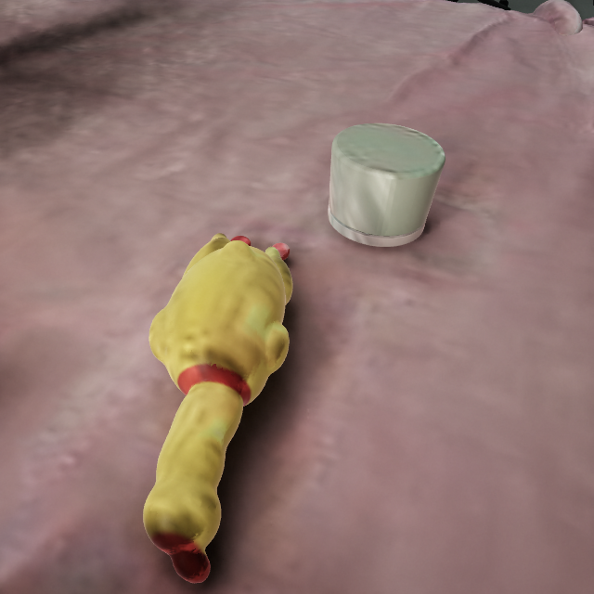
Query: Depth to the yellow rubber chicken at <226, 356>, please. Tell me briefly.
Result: The yellow rubber chicken at <226, 356> sits about 17.7 cm away.
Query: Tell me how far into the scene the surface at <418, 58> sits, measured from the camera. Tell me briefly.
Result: 49.2 cm.
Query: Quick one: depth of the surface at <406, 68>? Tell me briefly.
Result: Approximately 47.1 cm.
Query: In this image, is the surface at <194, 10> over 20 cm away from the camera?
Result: Yes
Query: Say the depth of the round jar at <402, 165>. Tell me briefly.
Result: Estimated at 25.5 cm.
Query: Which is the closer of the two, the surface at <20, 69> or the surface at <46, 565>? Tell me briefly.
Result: The surface at <46, 565>, by the look of it.
